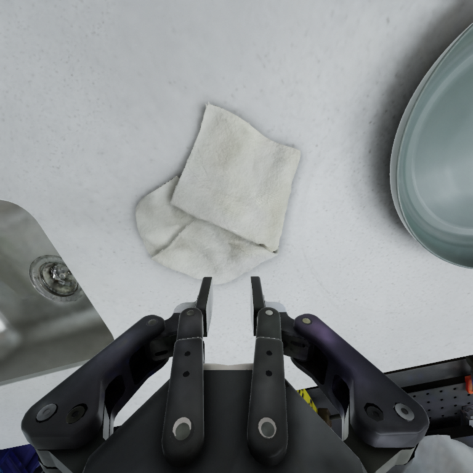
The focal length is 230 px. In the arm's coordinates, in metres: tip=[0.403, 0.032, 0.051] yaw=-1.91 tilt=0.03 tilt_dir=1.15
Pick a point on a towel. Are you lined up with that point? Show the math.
Towel: at (226, 173)
Going straight down, the gripper lands at: (236, 236)
Error right in the image: about -0.012 m
Error up in the image: about 0.072 m
Image right, in the arm's axes = (cos(yaw), sin(yaw)) = (cos(-1.91), sin(-1.91)) = (-0.333, -0.943)
Image up, in the arm's axes = (-sin(yaw), cos(yaw)) = (0.943, -0.333)
Move = error right * image right + error up * image up = -0.012 * (-0.333, -0.943) + 0.072 * (0.943, -0.333) = (0.072, -0.013) m
Goal = tip + move = (0.403, 0.032) + (0.072, -0.013) = (0.475, 0.019) m
Length of the move = sqrt(0.072^2 + (-0.013)^2) = 0.073 m
Lined up (within 0.02 m)? 0.073 >= 0.02, so no
